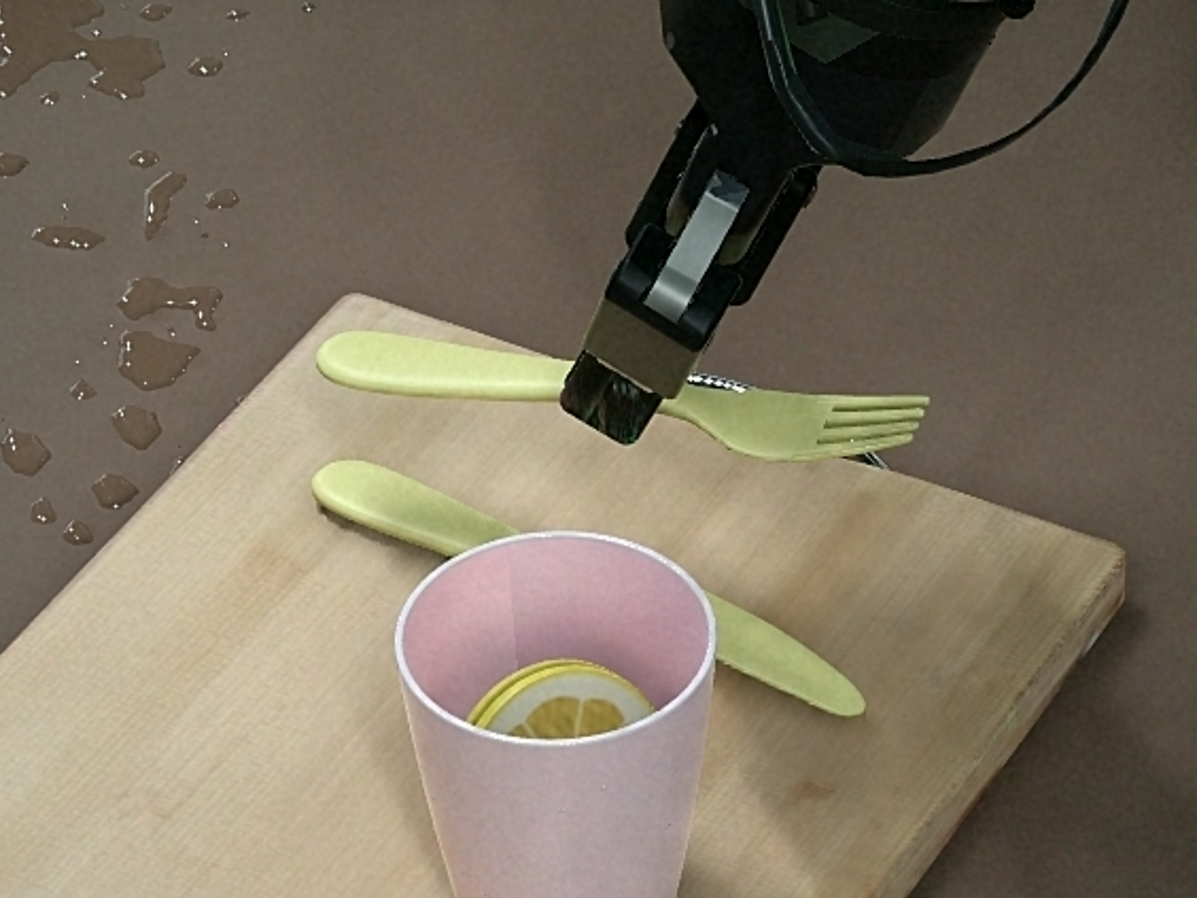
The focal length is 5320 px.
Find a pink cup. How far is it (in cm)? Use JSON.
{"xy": [546, 818], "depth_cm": 123.7}
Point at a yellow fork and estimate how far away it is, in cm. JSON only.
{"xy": [792, 429], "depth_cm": 134.5}
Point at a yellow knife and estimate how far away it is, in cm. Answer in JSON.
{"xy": [436, 514], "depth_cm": 140.2}
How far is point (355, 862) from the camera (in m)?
1.31
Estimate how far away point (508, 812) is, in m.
1.24
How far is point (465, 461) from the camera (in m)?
1.43
